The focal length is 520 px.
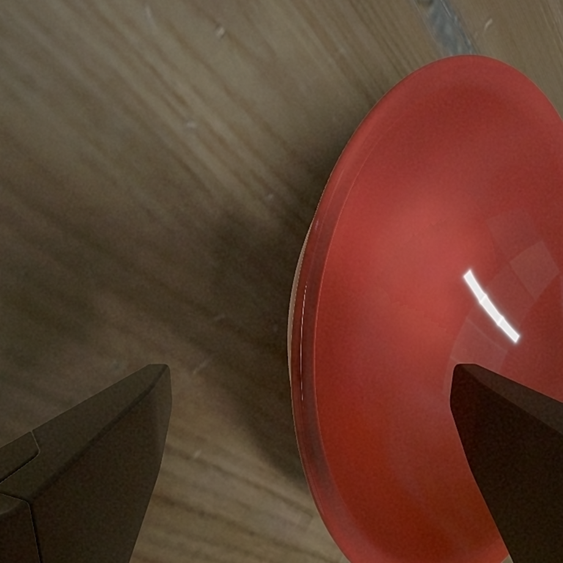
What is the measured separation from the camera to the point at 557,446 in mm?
73

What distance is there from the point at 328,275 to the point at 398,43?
10.7 cm

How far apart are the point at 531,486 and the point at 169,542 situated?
4.65 inches

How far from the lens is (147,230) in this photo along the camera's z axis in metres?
0.148

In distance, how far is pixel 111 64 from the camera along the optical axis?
0.139 m

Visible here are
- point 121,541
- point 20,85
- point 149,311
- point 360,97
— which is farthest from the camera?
point 360,97

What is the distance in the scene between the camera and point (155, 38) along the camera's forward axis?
146 millimetres

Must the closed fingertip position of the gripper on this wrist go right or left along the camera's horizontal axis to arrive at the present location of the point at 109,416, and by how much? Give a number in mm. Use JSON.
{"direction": "left", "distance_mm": 32}

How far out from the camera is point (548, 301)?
0.216 metres

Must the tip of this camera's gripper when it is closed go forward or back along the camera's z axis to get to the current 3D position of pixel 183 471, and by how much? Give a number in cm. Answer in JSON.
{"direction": "forward", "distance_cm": 5.1}

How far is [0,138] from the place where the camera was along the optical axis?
0.123 m

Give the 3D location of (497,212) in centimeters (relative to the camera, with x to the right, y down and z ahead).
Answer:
(8.7, -2.8, 20.8)

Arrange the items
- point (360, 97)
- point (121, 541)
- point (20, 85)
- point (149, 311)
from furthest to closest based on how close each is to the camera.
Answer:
point (360, 97) → point (149, 311) → point (20, 85) → point (121, 541)

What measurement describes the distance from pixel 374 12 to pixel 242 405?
0.157m

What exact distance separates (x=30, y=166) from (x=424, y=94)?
103 millimetres

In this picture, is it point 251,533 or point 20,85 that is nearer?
point 20,85

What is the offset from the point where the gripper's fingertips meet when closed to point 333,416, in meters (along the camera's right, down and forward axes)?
(0.011, 0.023, 0.063)

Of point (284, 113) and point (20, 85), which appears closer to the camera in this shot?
point (20, 85)

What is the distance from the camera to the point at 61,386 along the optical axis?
0.445 ft

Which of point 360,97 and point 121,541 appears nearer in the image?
point 121,541

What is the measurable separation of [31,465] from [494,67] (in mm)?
156

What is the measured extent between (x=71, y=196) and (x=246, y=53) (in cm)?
7.4

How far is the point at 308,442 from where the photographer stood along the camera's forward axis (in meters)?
0.115

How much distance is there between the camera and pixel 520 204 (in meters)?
0.205

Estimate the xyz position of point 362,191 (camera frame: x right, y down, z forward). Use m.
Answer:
(0.027, -0.030, 0.170)

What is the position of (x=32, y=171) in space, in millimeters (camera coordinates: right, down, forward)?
(-62, -27, 128)

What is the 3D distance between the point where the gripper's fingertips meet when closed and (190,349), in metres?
0.061
